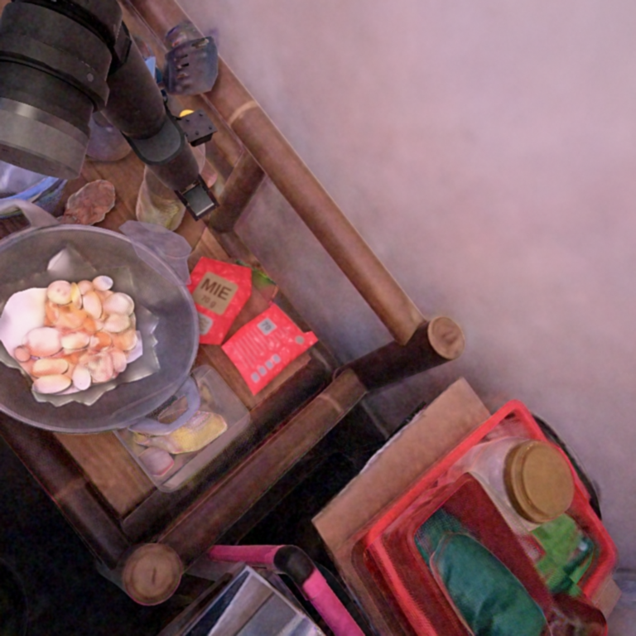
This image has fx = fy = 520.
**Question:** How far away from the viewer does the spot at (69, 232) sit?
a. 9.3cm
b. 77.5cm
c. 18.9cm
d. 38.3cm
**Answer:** b

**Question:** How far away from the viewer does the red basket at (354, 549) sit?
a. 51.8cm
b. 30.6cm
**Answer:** a

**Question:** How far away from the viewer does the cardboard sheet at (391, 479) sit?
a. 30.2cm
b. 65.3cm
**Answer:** b

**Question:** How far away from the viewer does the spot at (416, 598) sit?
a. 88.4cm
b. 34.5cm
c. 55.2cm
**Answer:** c

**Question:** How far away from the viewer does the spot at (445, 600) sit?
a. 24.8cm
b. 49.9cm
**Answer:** b

